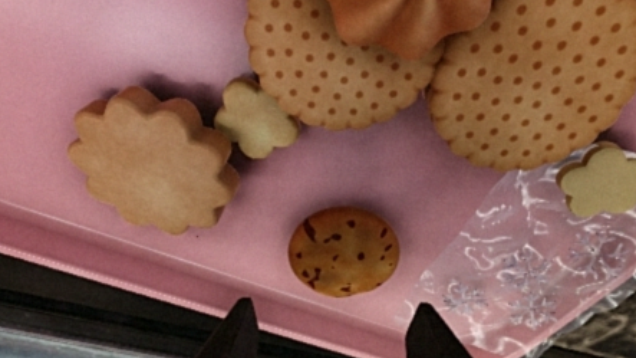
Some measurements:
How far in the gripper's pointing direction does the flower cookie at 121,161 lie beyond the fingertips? 1.7 centimetres.
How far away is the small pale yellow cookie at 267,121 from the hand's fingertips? 5.4 centimetres.
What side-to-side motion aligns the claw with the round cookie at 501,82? Right by 3.7 centimetres.
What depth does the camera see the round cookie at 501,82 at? 8.2 centimetres.
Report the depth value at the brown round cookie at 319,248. 11.2 centimetres.
